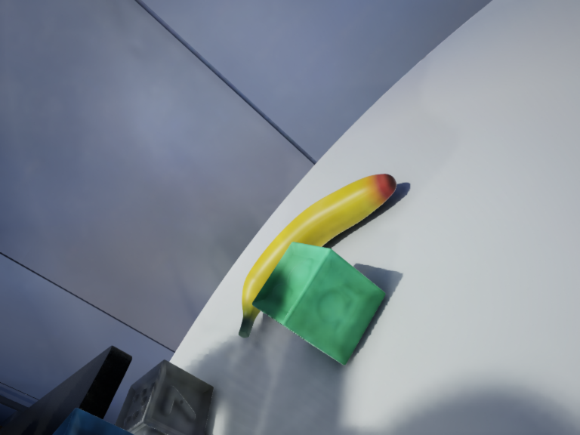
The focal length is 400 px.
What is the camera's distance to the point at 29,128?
120.4cm

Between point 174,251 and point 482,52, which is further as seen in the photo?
point 174,251

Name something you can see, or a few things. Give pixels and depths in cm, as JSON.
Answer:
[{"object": "green cube", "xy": [328, 303], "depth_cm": 24.7}]

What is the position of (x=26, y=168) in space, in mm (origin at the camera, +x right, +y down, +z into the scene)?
(-854, -158, 1305)

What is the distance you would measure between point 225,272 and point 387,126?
3.815ft

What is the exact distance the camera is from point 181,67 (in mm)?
1023

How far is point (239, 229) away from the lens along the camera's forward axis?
1.350 meters

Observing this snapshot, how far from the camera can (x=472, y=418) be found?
175mm

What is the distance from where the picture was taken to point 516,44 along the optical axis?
33.4 cm

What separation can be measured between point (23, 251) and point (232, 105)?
43.68 inches

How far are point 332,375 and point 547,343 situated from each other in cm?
12.8

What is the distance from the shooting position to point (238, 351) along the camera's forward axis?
0.369 metres

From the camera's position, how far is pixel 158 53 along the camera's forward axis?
100.9 cm

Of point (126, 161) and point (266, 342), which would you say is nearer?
point (266, 342)

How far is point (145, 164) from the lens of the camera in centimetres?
123.1

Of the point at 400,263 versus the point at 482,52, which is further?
the point at 482,52

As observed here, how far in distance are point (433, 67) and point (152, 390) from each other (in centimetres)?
41.0

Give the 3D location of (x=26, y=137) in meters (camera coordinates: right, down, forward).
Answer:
(-0.801, -0.244, 1.225)
